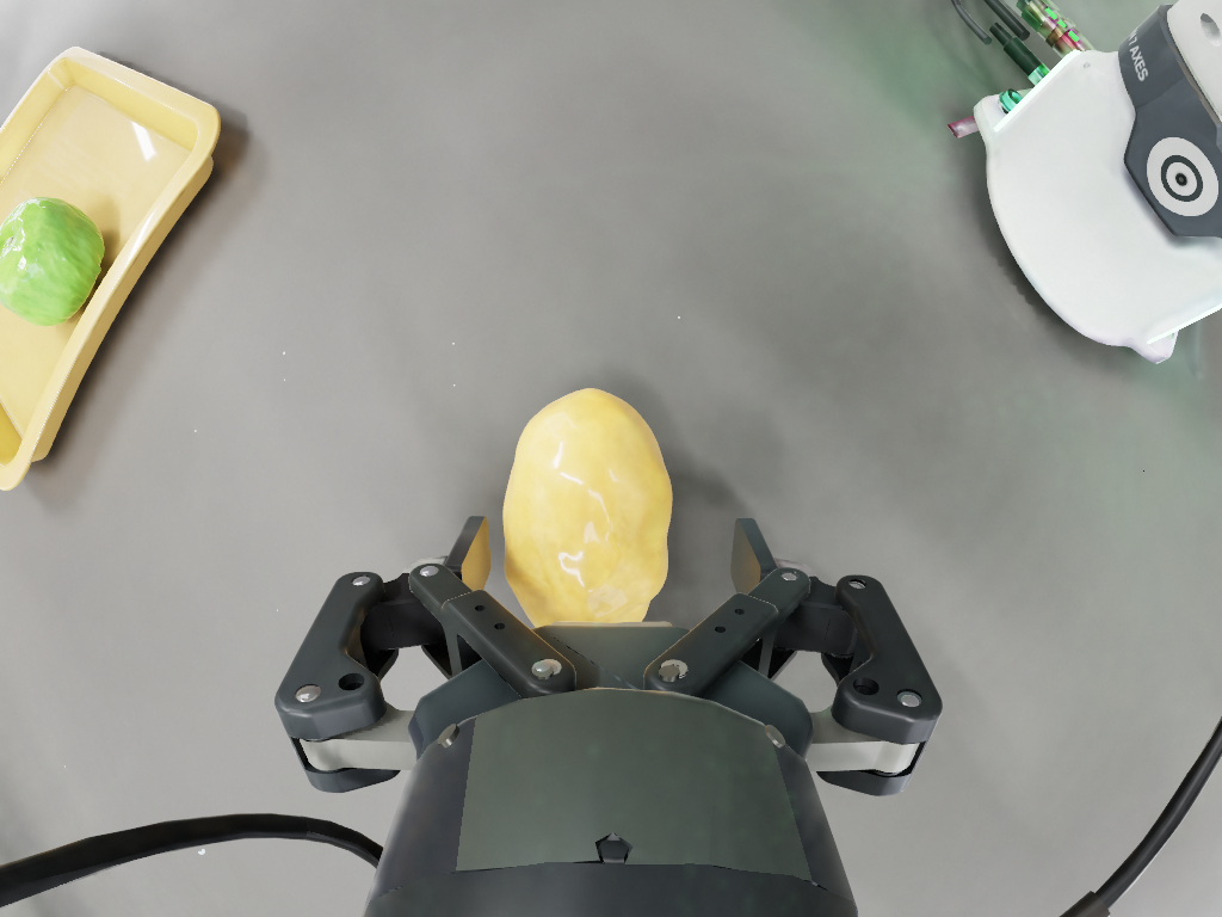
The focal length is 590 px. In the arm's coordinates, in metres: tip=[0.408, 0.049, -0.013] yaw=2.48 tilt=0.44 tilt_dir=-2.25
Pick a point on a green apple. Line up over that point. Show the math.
Green apple: at (39, 229)
Spot straight below the gripper: (608, 525)
Error right in the image ≈ -0.316 m
Error up in the image ≈ 0.148 m
Image right, in the arm's axes = (cos(yaw), sin(yaw)) = (cos(2.48), sin(2.48)) = (-0.789, 0.614)
Image up, in the arm's axes = (-sin(yaw), cos(yaw)) = (-0.614, -0.789)
Move = error right × image right + error up × image up = -0.316 × (-0.789, 0.614) + 0.148 × (-0.614, -0.789) = (0.158, -0.311) m
Target = tip + move = (0.408, 0.049) + (0.158, -0.311) = (0.566, -0.262) m
Length of the move = √(0.158² + (-0.311)²) = 0.349 m
Lined up already (within 0.02 m)? 0.349 ≥ 0.02, so no
